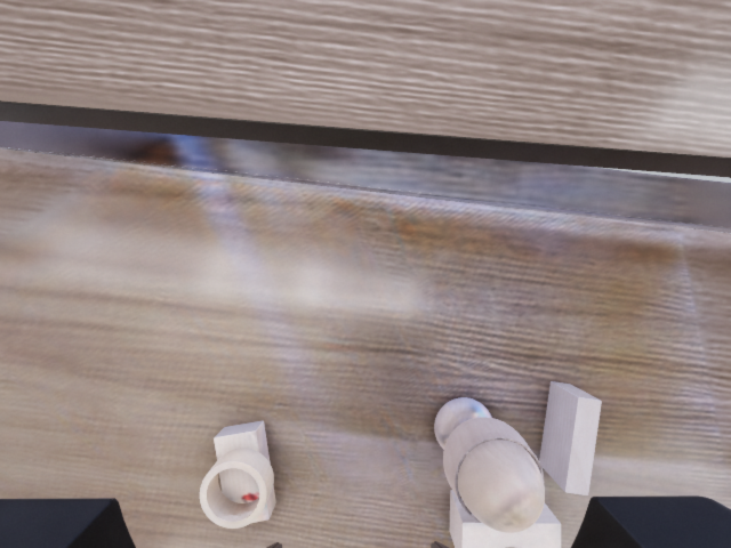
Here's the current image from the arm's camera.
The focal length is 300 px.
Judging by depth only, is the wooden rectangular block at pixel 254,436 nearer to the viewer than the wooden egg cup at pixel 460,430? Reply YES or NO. NO
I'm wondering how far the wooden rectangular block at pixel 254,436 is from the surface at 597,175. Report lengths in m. About 0.297 metres
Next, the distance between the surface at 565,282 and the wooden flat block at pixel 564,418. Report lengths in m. About 0.092 metres
